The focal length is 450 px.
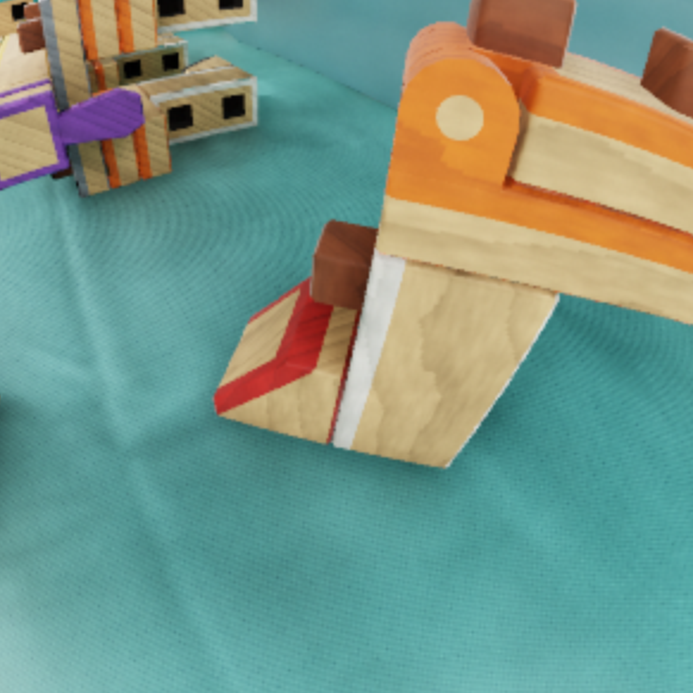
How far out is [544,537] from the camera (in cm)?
10.5

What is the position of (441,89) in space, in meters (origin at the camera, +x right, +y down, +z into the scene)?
(0.012, -0.030, 0.046)

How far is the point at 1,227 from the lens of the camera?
6.05 inches

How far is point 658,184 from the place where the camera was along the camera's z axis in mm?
48

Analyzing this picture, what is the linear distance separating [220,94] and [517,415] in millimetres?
212

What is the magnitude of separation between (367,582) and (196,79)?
245 mm

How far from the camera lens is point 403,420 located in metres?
0.100

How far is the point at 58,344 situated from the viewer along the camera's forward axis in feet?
0.400

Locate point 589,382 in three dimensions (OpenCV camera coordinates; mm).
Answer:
(84, 15, 140)

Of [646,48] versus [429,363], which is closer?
[429,363]

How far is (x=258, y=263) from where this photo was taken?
0.519ft

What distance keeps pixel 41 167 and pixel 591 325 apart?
0.711ft

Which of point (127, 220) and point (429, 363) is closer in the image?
point (429, 363)

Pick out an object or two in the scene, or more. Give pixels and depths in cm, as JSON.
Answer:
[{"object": "orange-trimmed wooden block", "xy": [629, 184], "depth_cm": 5.0}]

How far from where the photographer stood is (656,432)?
12.8 centimetres

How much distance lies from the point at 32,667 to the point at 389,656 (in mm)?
79

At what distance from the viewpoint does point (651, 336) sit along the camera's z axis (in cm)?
15.8

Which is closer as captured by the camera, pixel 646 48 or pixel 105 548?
pixel 105 548
